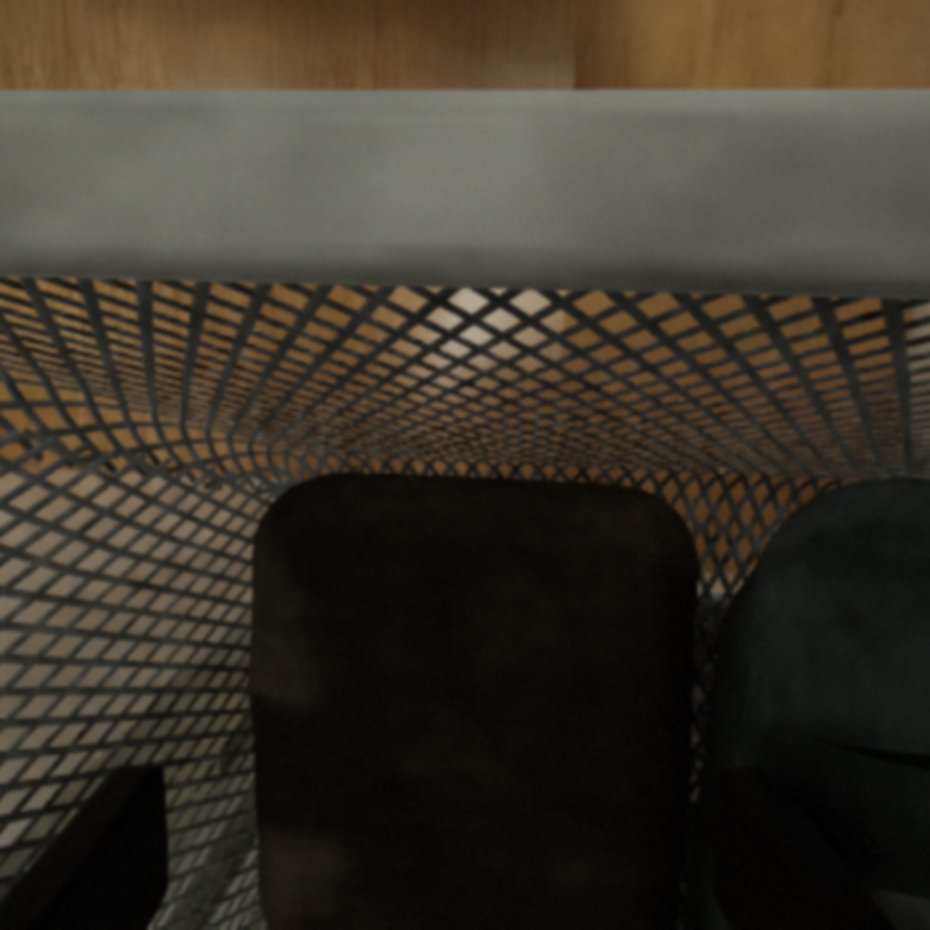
Looking down the gripper's axis, the fingertips are behind the surface at 440,638 by 1 cm.
Going by the hand-eye camera, the hand must shift toward the surface at 440,638 up.
In the wrist camera image, the vertical offset of the surface at 483,918 from the gripper's pointing line is 3 cm down.
For the fingertips to be even with the surface at 483,918, the arm must advance 1 cm.
